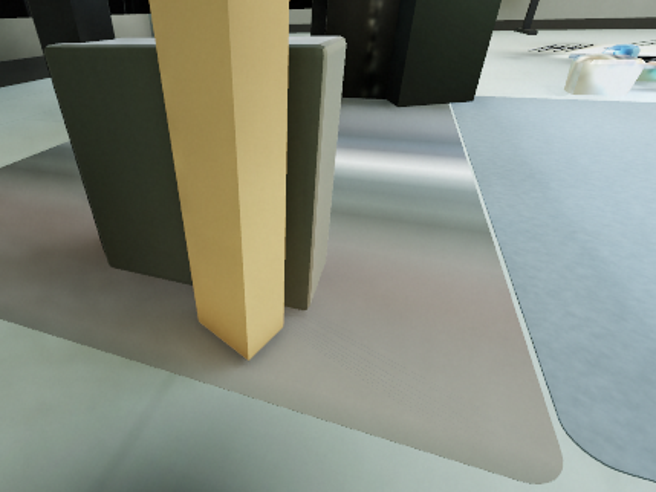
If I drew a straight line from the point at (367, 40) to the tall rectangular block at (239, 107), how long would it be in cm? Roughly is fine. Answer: Measured in 3D, the distance from the point at (367, 40) to the tall rectangular block at (239, 107) is 114 centimeters.
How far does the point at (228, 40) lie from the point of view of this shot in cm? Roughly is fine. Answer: The depth of the point at (228, 40) is 18 centimeters.
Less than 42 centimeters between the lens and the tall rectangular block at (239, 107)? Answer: yes
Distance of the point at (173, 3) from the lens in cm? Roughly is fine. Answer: From the look of it, the point at (173, 3) is 19 centimeters from the camera.
